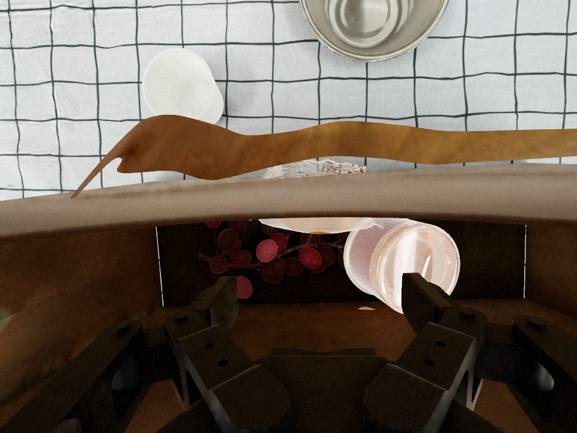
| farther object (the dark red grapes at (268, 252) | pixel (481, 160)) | the dark red grapes at (268, 252) |
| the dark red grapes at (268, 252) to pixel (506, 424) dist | 18.6 centimetres |
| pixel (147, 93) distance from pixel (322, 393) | 27.2 centimetres |
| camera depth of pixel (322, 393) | 6.5 centimetres |
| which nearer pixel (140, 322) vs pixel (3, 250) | pixel (140, 322) |
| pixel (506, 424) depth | 12.9 centimetres |
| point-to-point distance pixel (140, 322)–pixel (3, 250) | 11.1 centimetres |
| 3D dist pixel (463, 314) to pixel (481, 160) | 5.5 centimetres |
